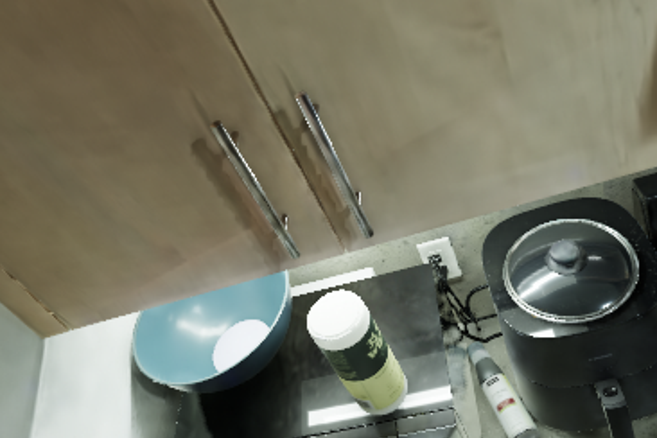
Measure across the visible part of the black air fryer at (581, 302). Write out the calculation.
Physical size ≈ 29.5 cm
Endpoints: (553, 203), (604, 380)
Apparent size = √((604 - 553)² + (380 - 203)²) = 184 px
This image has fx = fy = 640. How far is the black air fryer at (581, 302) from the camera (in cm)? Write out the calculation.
Depth = focal length × physical size / apparent size = 640 × 29.5 / 184 = 102.6 cm
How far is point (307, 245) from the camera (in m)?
0.783
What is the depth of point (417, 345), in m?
1.027
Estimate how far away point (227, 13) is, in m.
0.584
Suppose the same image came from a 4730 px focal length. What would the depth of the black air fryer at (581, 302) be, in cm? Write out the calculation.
Depth = focal length × physical size / apparent size = 4730 × 29.5 / 184 = 758.3 cm
